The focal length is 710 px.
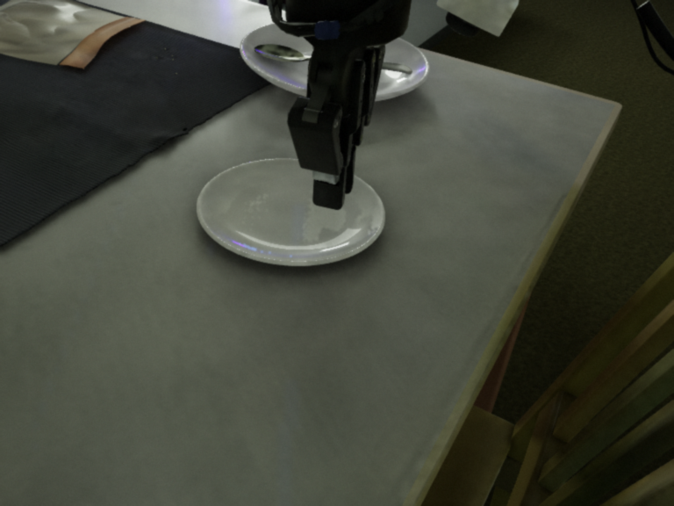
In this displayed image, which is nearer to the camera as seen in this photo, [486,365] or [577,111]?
[486,365]

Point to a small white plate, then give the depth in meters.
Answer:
[249, 196], 0.547 meters

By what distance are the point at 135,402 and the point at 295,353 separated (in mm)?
95

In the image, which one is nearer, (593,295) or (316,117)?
(316,117)

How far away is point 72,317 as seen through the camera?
43.2 cm

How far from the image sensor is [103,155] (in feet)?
1.91

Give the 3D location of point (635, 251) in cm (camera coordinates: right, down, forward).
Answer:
(78.8, -0.3, 188.2)

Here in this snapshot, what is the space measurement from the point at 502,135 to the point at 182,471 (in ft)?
1.50

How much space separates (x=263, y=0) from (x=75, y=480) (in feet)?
2.37

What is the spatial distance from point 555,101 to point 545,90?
2.6cm

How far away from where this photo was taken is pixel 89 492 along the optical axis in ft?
1.11

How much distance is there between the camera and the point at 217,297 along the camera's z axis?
45.9cm

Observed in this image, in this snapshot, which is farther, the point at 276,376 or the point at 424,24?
the point at 424,24

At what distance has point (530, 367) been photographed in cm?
150.2

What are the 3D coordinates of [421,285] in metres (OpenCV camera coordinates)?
(0.058, 0.022, 0.487)

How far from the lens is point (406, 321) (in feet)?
1.50

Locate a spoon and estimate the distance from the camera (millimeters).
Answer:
[275, 52], 743 millimeters

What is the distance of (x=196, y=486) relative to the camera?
34.8 cm

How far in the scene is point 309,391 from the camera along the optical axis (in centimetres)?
40.3
